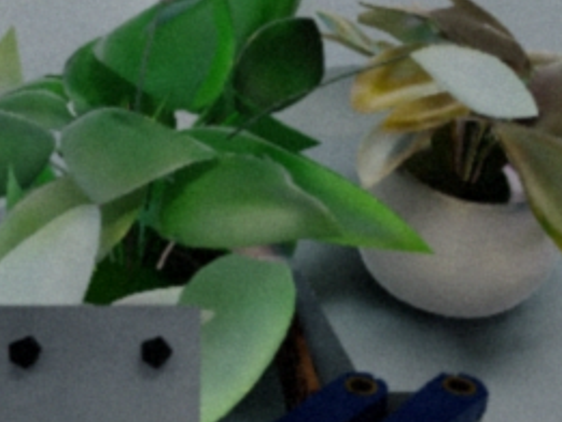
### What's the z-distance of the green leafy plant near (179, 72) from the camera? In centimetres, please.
18.9

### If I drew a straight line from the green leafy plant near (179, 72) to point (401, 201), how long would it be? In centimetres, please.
7.5

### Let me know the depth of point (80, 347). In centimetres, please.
9.5

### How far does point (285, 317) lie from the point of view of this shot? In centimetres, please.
16.3

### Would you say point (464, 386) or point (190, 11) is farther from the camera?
point (190, 11)

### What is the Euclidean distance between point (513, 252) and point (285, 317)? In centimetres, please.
8.5

